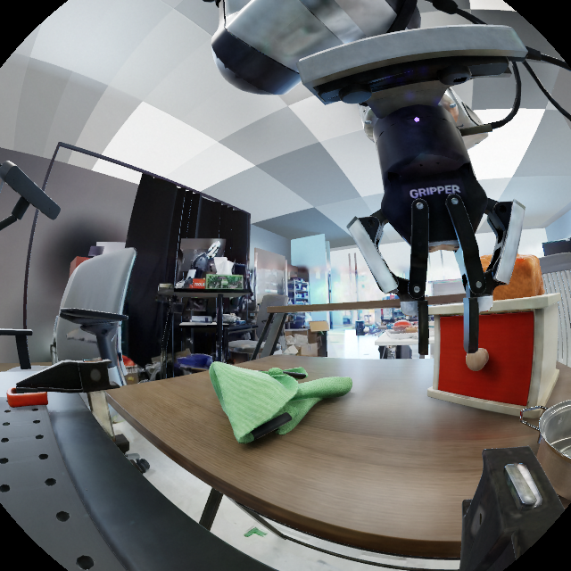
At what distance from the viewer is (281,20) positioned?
10.5cm

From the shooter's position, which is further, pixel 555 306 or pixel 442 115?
pixel 555 306

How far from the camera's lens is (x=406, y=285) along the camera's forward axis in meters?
0.156

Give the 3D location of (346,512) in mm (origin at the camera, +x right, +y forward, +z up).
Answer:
(33, 90, -122)

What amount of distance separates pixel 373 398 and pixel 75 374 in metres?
0.316

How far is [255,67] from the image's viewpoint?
0.147 meters

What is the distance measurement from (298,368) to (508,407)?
284 mm

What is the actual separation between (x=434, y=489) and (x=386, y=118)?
24.8cm

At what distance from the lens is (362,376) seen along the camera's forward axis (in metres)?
0.378

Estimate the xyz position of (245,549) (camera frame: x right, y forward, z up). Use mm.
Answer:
(-132, 475, -875)

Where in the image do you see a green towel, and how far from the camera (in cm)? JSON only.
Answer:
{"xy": [264, 391], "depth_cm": 22.1}

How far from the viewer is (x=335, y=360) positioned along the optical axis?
51.9 centimetres

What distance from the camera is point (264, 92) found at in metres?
0.179

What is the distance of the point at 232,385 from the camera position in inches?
8.50

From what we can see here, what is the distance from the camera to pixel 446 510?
0.071 meters

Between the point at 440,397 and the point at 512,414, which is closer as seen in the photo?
the point at 512,414

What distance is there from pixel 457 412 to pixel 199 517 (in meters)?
1.014

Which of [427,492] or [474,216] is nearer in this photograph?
[427,492]
